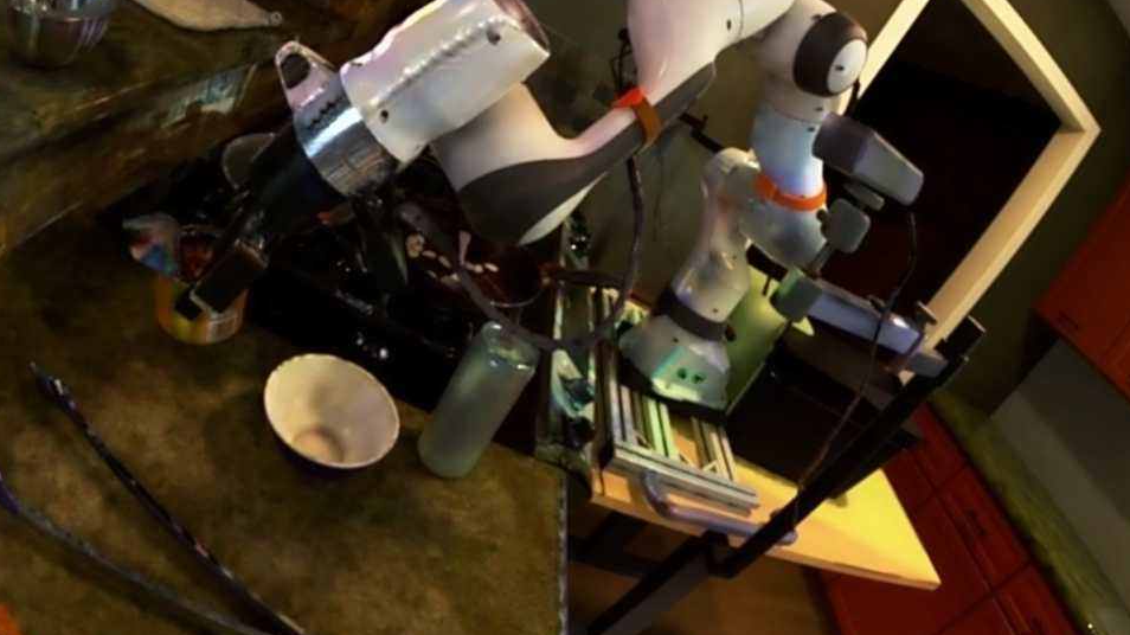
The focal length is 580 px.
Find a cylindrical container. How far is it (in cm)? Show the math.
Location: (464, 414)
Edges: (446, 387), (503, 418)
Size in pixels = sqrt((503 - 446)^2 + (418 - 387)^2) = 65 px
Actual size: about 5.5 cm
Distance = focal length * actual size / size in pixels = 580 * 5.5 / 65 = 49.1 cm
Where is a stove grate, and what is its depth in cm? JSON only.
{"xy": [331, 277], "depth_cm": 55.9}
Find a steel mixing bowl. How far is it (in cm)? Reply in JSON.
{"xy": [53, 24], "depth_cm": 24.4}
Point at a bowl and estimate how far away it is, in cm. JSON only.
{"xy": [313, 399], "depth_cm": 43.1}
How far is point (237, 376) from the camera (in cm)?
41.7
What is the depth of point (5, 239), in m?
0.286
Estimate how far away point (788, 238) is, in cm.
82.2
